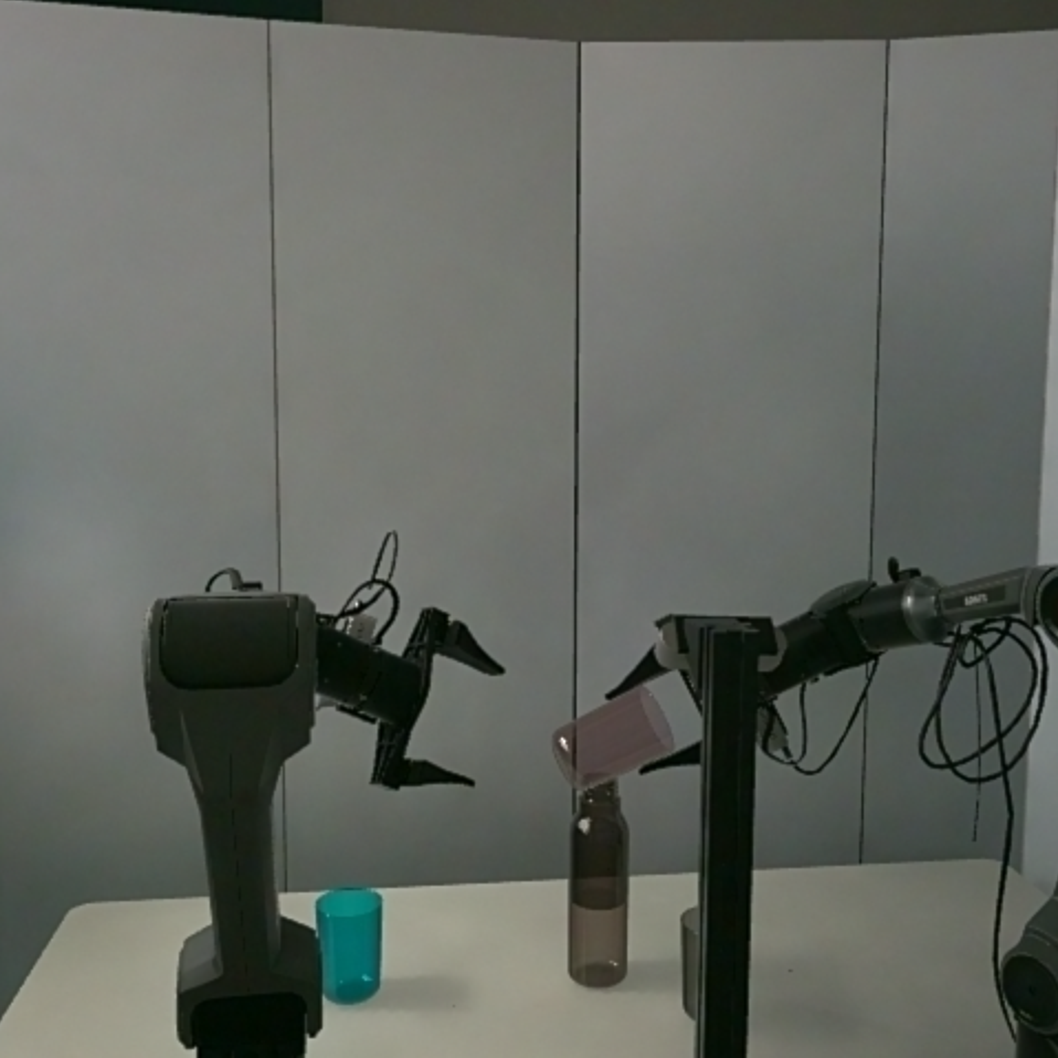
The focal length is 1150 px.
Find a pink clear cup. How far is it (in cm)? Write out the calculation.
Position in the image: (590, 738)
Endpoints: (559, 767), (664, 714)
Size in the image = √((664 - 559)² + (767 - 714)²) = 118 px
Real size ≈ 11.1 cm
Depth = focal length · real size / size in the image = 1150 · 11.1 / 118 = 108.2 cm
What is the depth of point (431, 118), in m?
1.522
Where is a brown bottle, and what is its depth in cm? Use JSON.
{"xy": [604, 853], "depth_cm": 120.2}
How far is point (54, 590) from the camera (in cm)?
147.2
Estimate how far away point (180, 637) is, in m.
0.656
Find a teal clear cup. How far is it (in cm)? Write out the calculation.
Position in the image: (345, 908)
Endpoints: (348, 888), (348, 1004)
Size in the image = 1004 - 888 = 116 px
Real size ≈ 11.6 cm
Depth = focal length · real size / size in the image = 1150 · 11.6 / 116 = 115.0 cm
